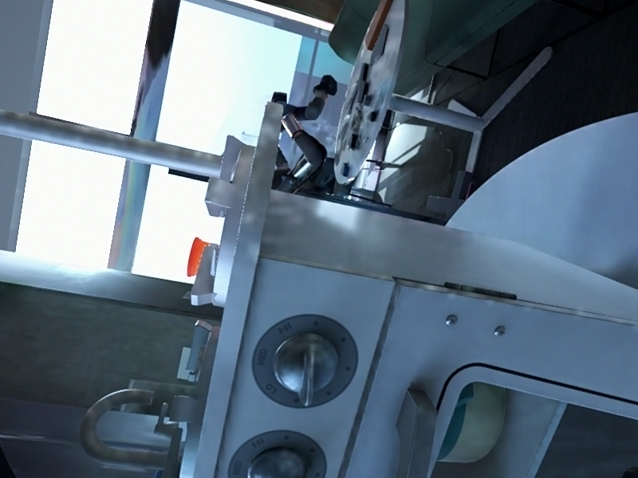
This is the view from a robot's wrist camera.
Query: i need the depth for the point at (x=239, y=195)
[A] 472 millimetres
[B] 120 millimetres
[C] 238 millimetres
[D] 937 millimetres
Result: [C] 238 millimetres
Query: Do you think the point at (x=293, y=362) or the point at (x=558, y=1) is closer to the camera?
[A] the point at (x=293, y=362)
[B] the point at (x=558, y=1)
Result: [A] the point at (x=293, y=362)
Query: Does the point at (x=632, y=382) sit beyond the 400 millimetres mark from the camera?
[A] Yes
[B] No
Result: [B] No
Query: Check which of the point at (x=506, y=12) and the point at (x=392, y=471) is farther from the camera.
[A] the point at (x=392, y=471)
[B] the point at (x=506, y=12)
Result: [B] the point at (x=506, y=12)
Query: Taking 500 millimetres as the threshold, is the point at (x=630, y=406) beyond it from the camera?
[A] Yes
[B] No
Result: [B] No
